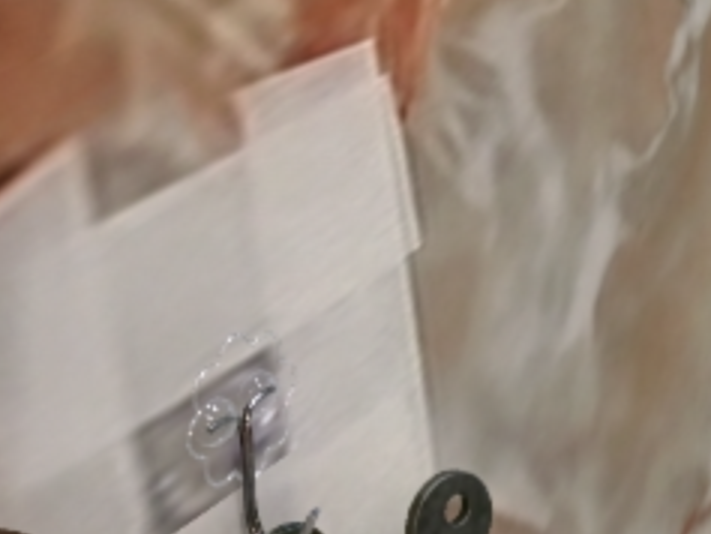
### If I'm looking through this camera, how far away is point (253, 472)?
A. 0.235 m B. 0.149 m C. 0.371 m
C. 0.371 m

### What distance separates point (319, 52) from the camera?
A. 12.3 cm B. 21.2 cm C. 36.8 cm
C. 36.8 cm

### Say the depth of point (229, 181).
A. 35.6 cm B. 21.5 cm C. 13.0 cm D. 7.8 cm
A. 35.6 cm

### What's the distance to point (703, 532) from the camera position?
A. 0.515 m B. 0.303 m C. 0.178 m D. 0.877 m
A. 0.515 m

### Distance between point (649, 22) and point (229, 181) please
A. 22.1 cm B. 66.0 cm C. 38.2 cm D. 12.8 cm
D. 12.8 cm

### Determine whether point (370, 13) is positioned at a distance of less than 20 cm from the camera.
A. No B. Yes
A. No

